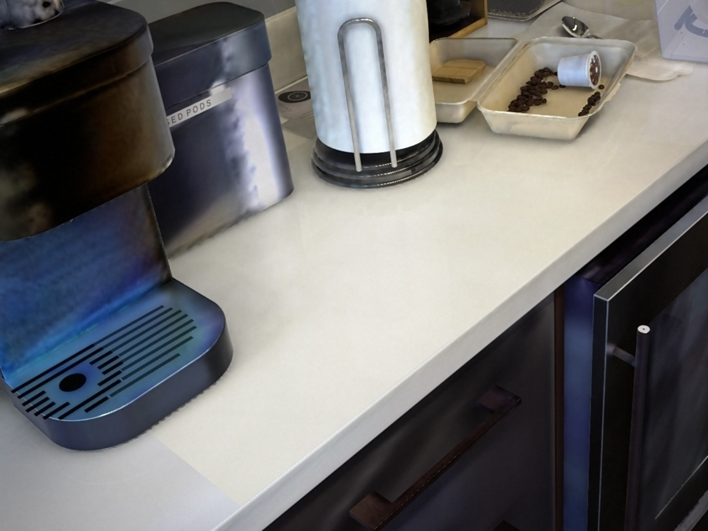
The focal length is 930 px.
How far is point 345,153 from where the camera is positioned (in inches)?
44.69

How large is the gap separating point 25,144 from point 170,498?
29.9 cm

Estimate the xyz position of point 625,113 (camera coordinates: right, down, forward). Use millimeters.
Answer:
(348, -195, 1186)

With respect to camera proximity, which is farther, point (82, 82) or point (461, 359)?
point (461, 359)

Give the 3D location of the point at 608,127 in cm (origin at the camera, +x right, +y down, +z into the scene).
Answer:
(31.9, -17.3, 116.1)

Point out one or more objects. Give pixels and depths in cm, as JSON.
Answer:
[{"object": "wooden block", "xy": [456, 67], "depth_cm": 133.7}, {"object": "drip tray grate", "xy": [90, 365], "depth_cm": 83.4}, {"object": "paper towel holder", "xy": [367, 159], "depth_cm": 111.5}]

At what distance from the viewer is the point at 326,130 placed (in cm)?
110.5

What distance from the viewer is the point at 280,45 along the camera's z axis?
1.36 m

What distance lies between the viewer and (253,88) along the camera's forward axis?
102.7 centimetres

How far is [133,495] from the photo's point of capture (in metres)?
0.75

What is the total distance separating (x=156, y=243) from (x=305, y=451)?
26.7cm

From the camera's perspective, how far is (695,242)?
3.533 feet

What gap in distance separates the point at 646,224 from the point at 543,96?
10.66 inches

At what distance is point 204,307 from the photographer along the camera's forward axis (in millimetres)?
885

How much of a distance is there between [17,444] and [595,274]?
605 mm

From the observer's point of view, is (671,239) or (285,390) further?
(671,239)

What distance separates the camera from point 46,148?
26.19 inches
